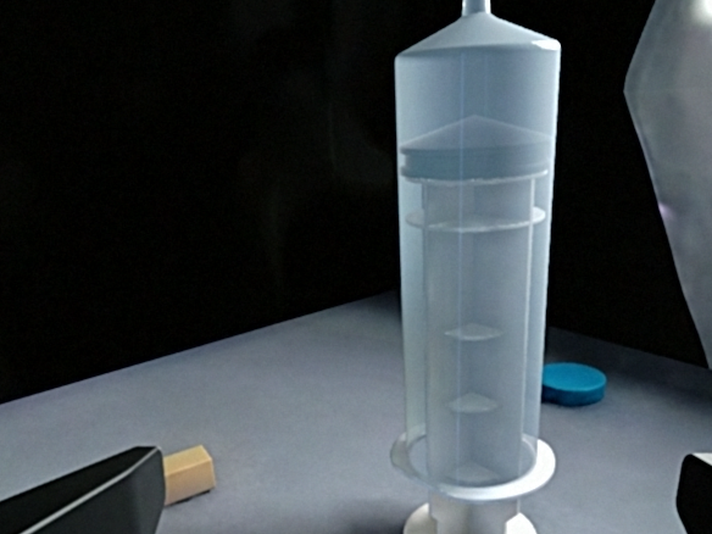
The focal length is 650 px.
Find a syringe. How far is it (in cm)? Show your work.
Pixel: (457, 373)
Edges: (401, 264), (547, 266)
Apparent span = √((547 − 401)² + (266 − 264)²) = 146 px
True span ≈ 6.4 cm
Distance = focal length × true span / apparent span = 650 × 6.4 / 146 = 28.5 cm
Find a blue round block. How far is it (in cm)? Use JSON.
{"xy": [580, 378], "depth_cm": 51.4}
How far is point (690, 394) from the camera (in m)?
0.507
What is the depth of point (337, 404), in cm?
53.4
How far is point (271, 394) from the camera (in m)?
0.561
